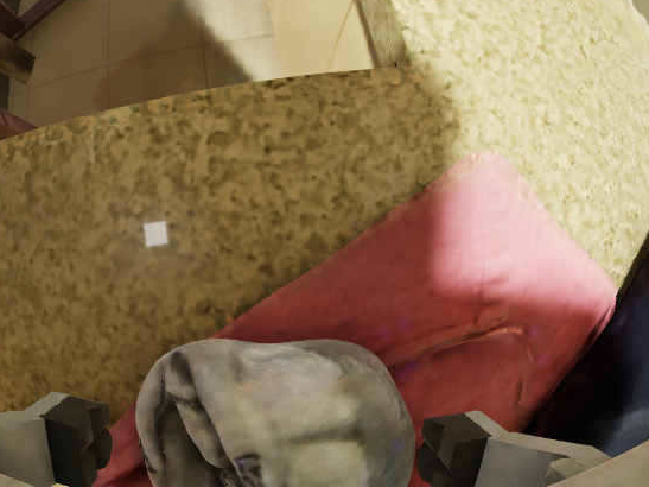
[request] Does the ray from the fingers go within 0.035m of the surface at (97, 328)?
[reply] No
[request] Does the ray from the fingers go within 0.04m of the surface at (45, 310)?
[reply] No
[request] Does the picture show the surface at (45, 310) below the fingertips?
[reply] No
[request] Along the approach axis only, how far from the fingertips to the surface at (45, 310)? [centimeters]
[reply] 5.7
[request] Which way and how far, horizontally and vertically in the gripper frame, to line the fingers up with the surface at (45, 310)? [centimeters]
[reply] left 9.4; up 1.9
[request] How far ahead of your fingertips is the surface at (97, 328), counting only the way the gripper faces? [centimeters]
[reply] 5.7
